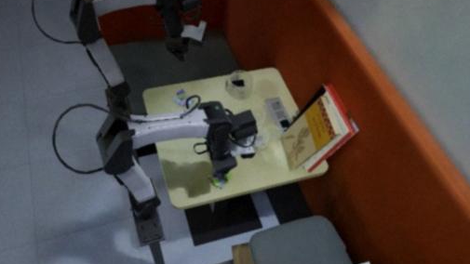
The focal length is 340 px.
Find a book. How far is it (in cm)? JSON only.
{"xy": [318, 116], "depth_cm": 113.4}
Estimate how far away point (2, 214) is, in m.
1.872
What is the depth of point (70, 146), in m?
2.112
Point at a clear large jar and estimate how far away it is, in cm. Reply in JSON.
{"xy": [243, 91], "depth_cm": 136.6}
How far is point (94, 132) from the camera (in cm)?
217.5
